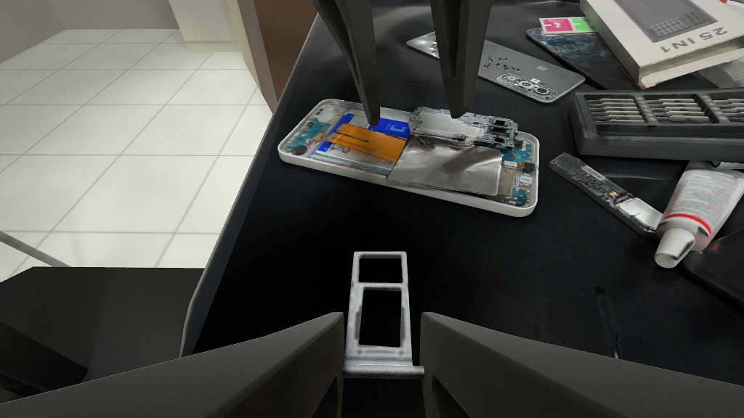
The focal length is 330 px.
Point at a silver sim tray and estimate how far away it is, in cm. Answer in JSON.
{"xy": [389, 368], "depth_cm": 7.1}
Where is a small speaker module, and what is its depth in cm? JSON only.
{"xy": [597, 186], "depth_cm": 19.5}
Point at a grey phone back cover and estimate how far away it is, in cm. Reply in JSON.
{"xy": [542, 76], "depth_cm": 29.5}
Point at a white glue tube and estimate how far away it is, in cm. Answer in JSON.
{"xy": [705, 204], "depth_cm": 16.3}
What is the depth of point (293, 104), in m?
0.268
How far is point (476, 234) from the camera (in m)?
0.176
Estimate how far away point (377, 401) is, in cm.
12.2
